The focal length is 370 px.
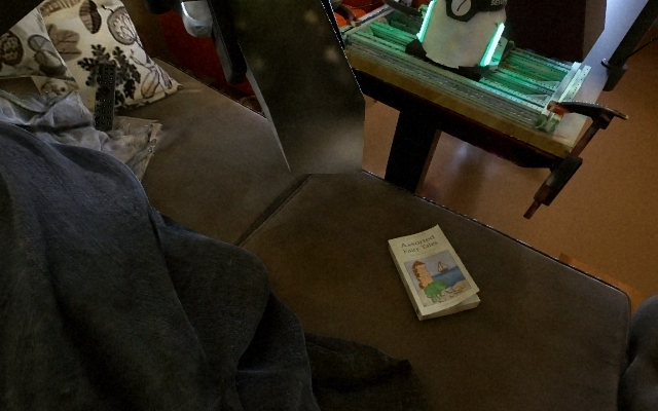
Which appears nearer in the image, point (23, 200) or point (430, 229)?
point (23, 200)

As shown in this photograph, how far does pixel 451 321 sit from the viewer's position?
2.408ft

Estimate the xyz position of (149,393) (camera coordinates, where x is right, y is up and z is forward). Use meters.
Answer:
(-0.167, -0.175, 0.344)

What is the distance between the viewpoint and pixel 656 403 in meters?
0.591

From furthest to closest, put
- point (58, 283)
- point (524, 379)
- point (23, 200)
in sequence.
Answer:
point (524, 379), point (23, 200), point (58, 283)

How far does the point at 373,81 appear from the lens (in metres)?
0.855

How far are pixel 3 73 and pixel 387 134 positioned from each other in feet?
4.808

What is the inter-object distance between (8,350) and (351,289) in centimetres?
54.8

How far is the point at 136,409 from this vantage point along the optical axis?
0.344 meters

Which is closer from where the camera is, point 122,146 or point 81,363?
point 81,363

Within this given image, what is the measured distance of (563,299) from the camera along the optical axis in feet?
2.532

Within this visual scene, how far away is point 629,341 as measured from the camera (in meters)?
0.741

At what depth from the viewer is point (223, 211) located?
901 millimetres

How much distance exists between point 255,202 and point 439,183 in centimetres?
99.4

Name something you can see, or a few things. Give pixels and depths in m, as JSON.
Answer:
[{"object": "book", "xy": [434, 275], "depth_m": 0.773}, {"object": "black remote", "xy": [106, 70], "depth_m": 0.983}]

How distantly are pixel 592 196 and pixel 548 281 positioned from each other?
3.790 ft

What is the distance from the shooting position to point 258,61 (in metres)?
0.172

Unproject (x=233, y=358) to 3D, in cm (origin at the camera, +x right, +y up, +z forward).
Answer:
(-10.0, -16.1, 38.9)
